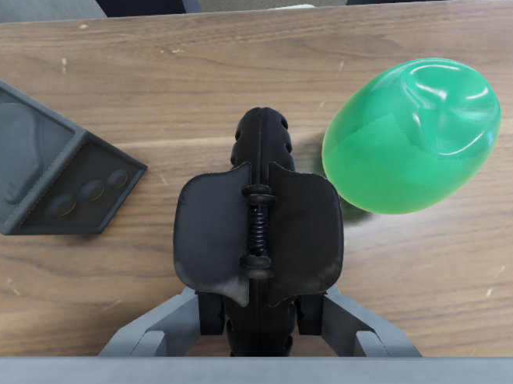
approach-axis distance from the fingertips to the dark gray block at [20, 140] - 0.9 centimeters.
the surface at [198, 42] approach depth from fingertips - 9.9 centimeters.
pre-approach gripper alignment for the dark gray block - Left by 10.5 centimeters, then up by 6.4 centimeters.
the surface at [340, 103] from gripper fingertips - 13.6 centimeters.
jaw tips to the surface at [463, 279] forward along the gripper's axis - 3.4 centimeters.
